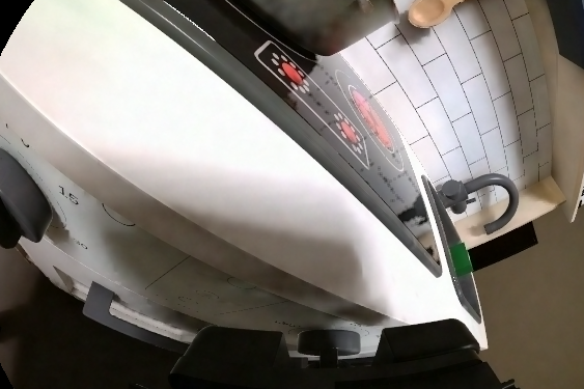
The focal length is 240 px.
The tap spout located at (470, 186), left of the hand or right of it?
Right, judging by the image.
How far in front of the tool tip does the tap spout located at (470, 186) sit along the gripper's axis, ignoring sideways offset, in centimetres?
The tap spout located at (470, 186): 24 centimetres.
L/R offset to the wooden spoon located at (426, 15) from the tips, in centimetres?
Should be 10 centimetres right.
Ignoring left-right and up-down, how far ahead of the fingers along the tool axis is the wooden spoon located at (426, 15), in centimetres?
Close to 11 centimetres.
